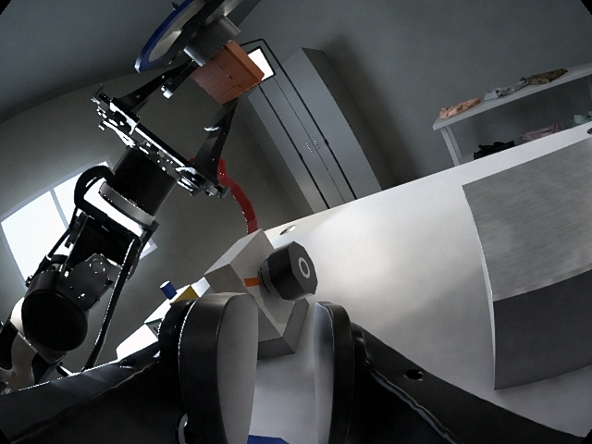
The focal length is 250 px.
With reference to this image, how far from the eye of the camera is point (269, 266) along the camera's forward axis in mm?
260

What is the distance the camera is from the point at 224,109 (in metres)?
0.23

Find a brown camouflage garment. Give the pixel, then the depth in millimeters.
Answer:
[538, 80], 839 millimeters

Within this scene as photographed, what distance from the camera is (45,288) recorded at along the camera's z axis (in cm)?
12.1

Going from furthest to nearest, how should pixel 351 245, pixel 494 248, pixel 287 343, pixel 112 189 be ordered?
pixel 351 245
pixel 287 343
pixel 112 189
pixel 494 248

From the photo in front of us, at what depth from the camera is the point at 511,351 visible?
0.09 meters

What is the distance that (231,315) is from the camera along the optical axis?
0.147 feet

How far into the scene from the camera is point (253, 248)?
28.5 centimetres

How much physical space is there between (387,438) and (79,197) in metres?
0.22

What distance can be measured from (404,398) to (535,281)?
0.321 feet

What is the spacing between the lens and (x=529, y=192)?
0.390 feet

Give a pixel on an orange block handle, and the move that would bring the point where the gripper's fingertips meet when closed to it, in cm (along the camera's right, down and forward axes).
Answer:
[209, 52], offset (-6.2, -16.4, 7.3)

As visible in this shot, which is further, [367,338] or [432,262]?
[432,262]

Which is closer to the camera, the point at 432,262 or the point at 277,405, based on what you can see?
the point at 277,405

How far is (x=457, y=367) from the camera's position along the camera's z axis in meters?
0.14

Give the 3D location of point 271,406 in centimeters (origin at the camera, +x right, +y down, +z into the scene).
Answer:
(-2.4, 18.2, 19.7)

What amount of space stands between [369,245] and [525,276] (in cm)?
34.7

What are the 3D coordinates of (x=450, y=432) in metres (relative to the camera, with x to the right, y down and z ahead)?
(0.017, 0.023, 0.016)

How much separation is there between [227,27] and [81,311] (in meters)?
0.26
